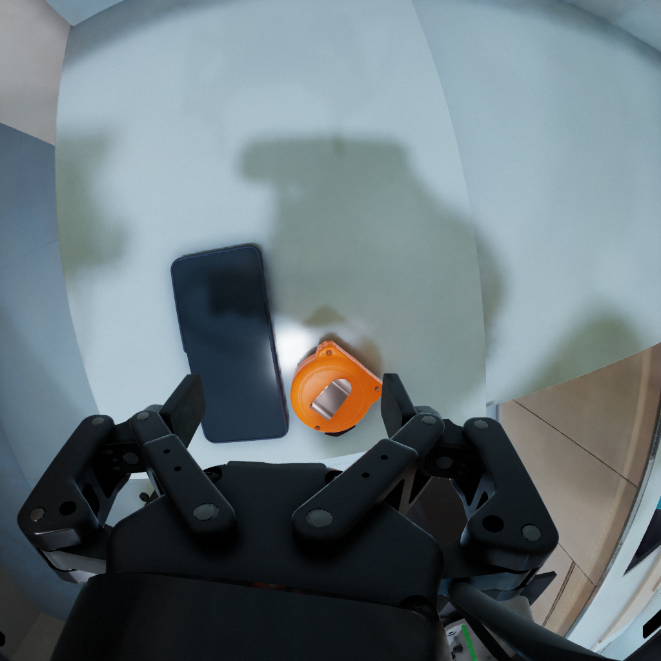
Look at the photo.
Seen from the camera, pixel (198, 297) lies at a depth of 0.26 m.
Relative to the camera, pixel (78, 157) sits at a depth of 0.24 m.
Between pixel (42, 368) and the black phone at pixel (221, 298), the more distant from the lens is pixel (42, 368).
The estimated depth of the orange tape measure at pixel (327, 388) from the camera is 0.26 m.
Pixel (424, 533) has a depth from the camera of 0.07 m.
